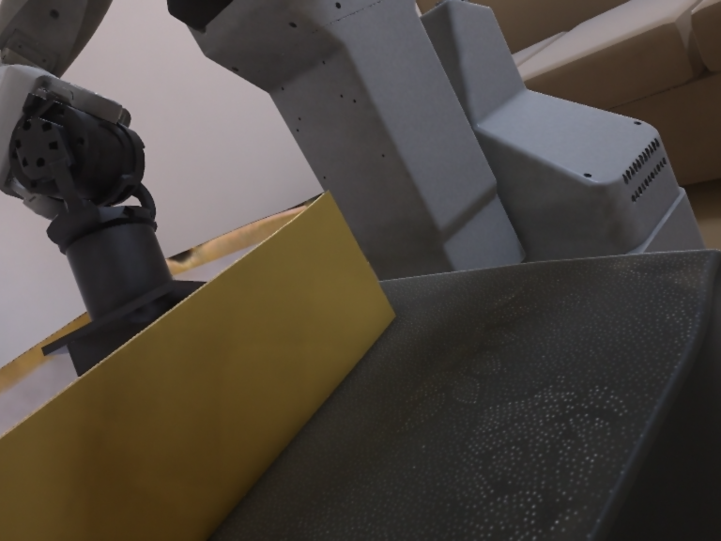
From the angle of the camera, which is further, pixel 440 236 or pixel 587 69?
pixel 587 69

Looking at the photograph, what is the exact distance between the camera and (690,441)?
25.2cm

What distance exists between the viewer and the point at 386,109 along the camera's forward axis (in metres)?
0.77

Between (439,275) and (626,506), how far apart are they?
12.36 inches

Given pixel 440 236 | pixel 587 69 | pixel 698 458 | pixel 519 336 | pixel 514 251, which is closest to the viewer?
pixel 698 458

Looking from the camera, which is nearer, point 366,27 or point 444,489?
point 444,489

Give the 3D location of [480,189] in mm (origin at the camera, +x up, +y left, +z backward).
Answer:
(115, -170, -858)

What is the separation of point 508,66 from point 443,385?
78.6cm

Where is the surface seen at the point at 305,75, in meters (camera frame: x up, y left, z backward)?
(0.253, 0.070, -0.803)

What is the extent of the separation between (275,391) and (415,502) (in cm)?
14.2

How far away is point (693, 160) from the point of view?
1342 millimetres

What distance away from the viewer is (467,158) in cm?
84.8

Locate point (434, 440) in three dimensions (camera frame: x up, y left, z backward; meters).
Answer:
(-0.088, -0.038, -0.314)

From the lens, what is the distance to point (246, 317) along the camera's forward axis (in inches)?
15.17

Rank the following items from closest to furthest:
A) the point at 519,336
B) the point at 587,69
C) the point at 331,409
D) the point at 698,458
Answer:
the point at 698,458 < the point at 519,336 < the point at 331,409 < the point at 587,69

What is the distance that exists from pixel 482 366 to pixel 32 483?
231mm

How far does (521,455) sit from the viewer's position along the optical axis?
26.8 cm

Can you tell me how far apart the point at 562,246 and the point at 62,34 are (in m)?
0.74

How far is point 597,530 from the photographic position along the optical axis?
0.705ft

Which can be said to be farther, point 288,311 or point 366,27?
point 366,27

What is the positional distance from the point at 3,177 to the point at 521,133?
0.69 m

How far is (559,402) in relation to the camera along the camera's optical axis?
0.935 ft

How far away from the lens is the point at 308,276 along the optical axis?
0.43 metres
